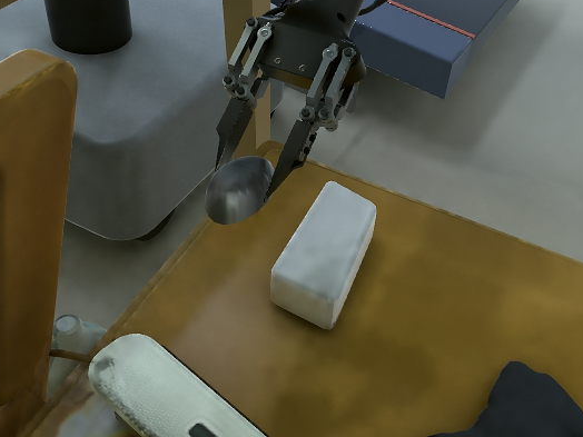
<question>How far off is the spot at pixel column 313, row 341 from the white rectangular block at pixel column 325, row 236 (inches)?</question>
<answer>3.7 inches</answer>
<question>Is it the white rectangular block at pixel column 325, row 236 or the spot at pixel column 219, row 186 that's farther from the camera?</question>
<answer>the white rectangular block at pixel column 325, row 236</answer>
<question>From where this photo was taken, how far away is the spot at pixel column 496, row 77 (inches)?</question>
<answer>66.8 inches</answer>
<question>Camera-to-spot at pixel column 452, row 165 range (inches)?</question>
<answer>57.6 inches</answer>
